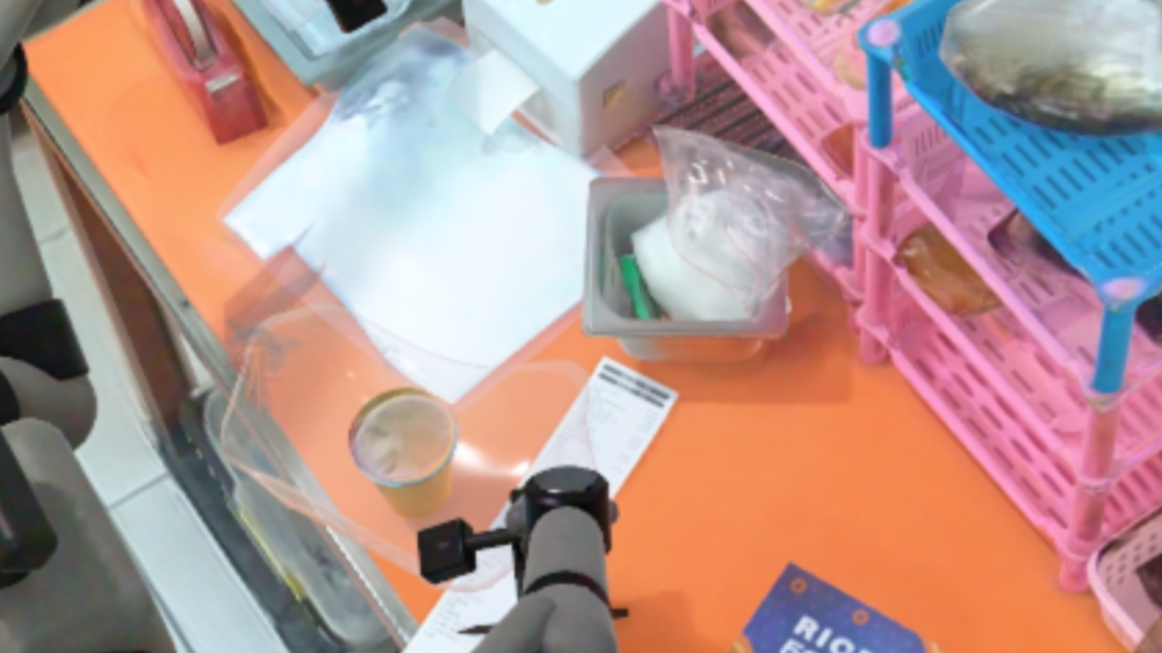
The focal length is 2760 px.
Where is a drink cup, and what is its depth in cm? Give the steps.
Location: (394, 427)
Edges: (403, 387), (403, 517)
Size in pixels = 517 - 387 = 130 px
Physical size ≈ 11.7 cm
Depth = focal length · physical size / size in pixels = 2760 · 11.7 / 130 = 248.4 cm
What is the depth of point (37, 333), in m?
2.06
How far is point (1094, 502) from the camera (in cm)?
218.9
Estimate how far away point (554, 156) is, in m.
2.55
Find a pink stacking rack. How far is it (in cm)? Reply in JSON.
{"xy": [1016, 430], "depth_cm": 239.7}
